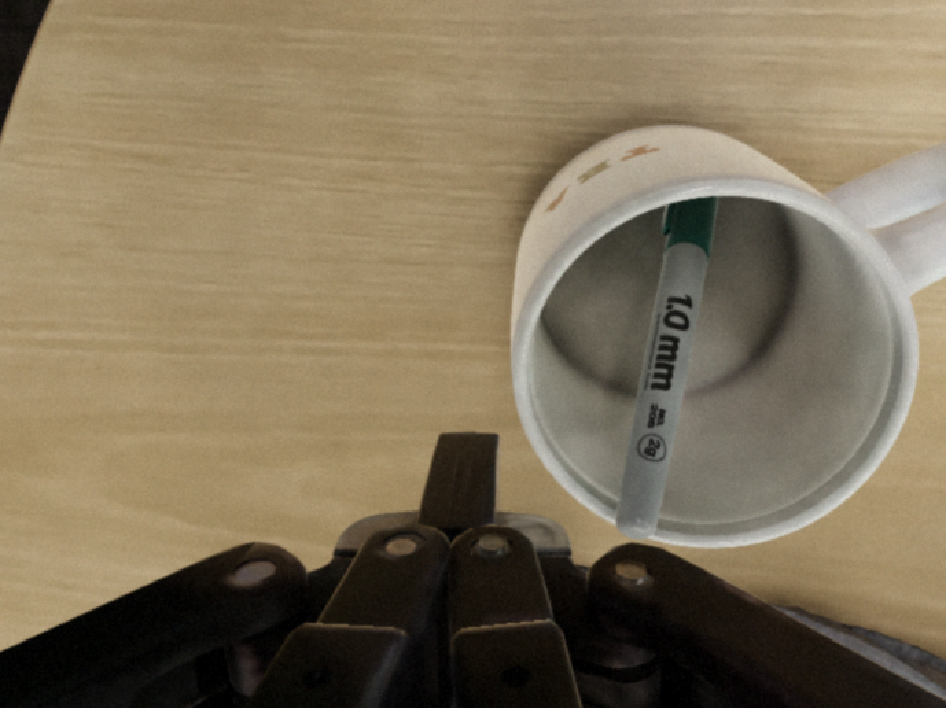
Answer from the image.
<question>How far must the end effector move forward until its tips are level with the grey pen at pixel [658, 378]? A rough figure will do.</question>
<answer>about 4 centimetres</answer>
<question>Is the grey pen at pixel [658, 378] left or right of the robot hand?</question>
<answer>right</answer>
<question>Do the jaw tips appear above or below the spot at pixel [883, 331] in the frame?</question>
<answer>below</answer>
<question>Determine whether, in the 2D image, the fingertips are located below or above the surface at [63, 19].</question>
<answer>below</answer>
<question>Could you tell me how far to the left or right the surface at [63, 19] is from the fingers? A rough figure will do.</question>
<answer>14 centimetres left</answer>
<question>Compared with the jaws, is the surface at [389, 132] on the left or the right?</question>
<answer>left</answer>
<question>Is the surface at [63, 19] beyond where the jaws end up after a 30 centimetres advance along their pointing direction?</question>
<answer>no</answer>
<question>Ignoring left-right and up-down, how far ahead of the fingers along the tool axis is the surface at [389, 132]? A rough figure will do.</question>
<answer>about 13 centimetres</answer>
